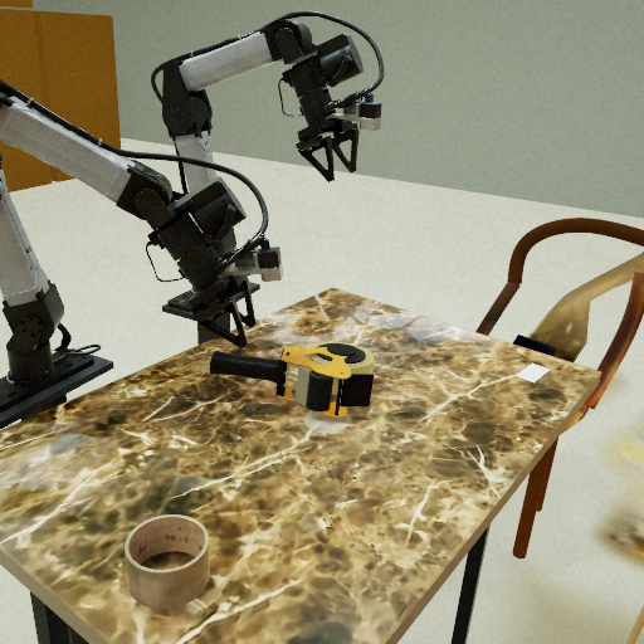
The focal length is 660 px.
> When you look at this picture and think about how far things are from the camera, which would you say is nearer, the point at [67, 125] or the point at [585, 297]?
The point at [67, 125].
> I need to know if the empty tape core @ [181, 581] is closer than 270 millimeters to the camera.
No.
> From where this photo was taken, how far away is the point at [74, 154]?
893 millimeters.
